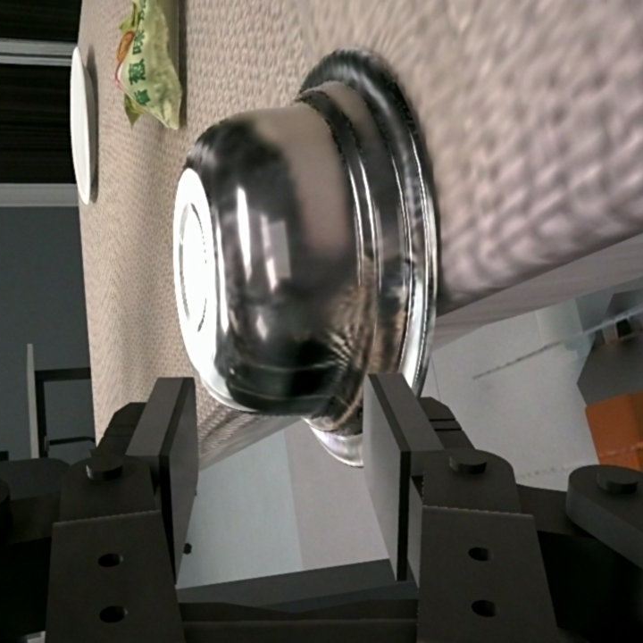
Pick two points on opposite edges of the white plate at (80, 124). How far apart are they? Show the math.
True size: about 16.2 cm
Edge pixels: (83, 64), (83, 200)
Size in pixels = 200 - 64 = 136 px
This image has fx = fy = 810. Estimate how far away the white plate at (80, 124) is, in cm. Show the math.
Depth = focal length * true size / size in pixels = 810 * 16.2 / 136 = 96.5 cm
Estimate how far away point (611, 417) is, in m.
1.059
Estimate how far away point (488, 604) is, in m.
0.075
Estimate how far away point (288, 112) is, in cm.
23.3
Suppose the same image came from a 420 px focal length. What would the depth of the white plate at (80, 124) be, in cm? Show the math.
Depth = focal length * true size / size in pixels = 420 * 16.2 / 136 = 50.0 cm
